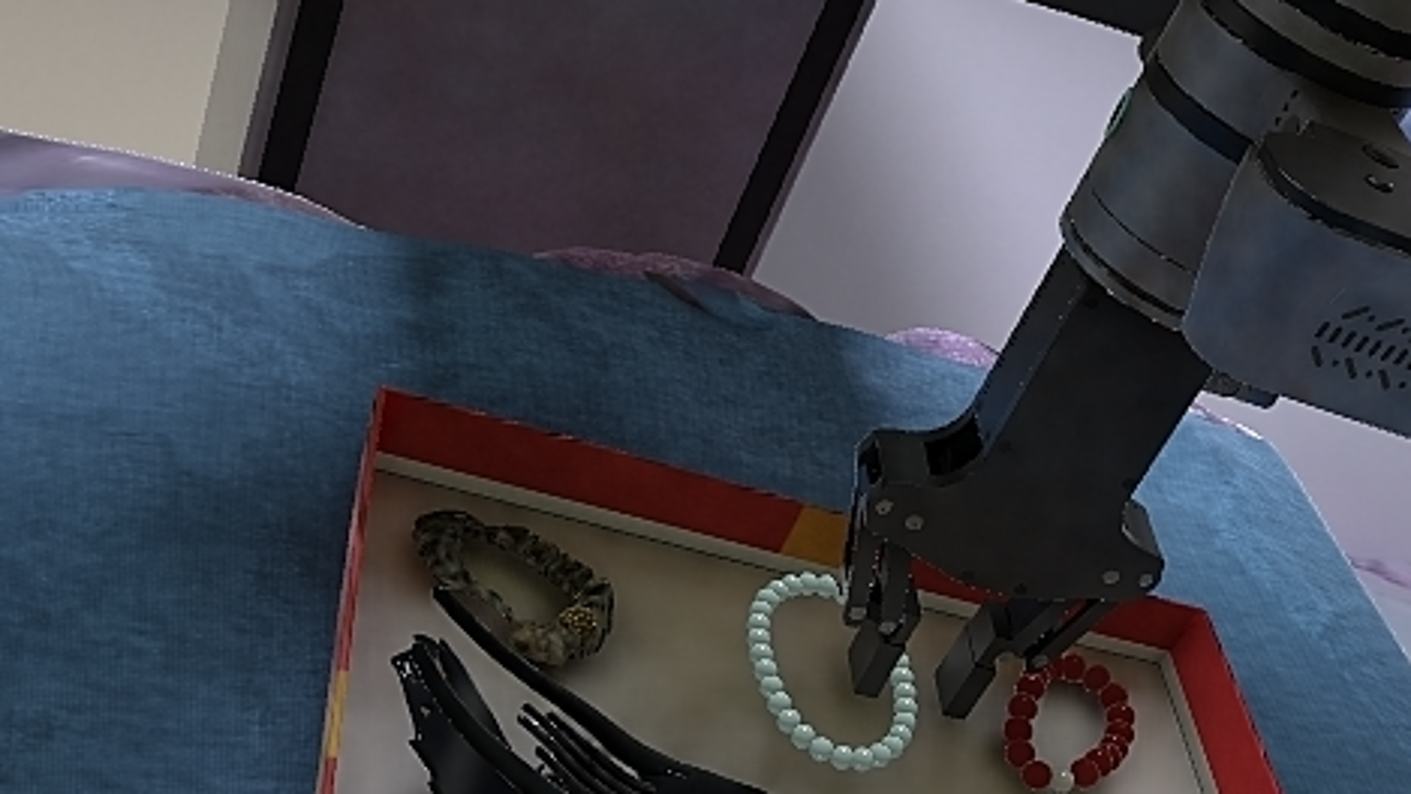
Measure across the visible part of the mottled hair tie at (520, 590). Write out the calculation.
True span ~ 6.2 cm
Endpoints: (415, 523), (604, 643)
Span in the image = sqrt((604 - 415)**2 + (643 - 523)**2) = 224 px
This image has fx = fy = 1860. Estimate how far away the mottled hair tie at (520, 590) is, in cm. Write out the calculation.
Depth = focal length * true span / span in the image = 1860 * 6.2 / 224 = 51.5 cm
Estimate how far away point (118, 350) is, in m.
0.529
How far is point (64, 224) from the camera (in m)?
0.554
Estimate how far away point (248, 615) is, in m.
0.475
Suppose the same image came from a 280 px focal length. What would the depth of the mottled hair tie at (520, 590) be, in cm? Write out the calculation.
Depth = focal length * true span / span in the image = 280 * 6.2 / 224 = 7.8 cm
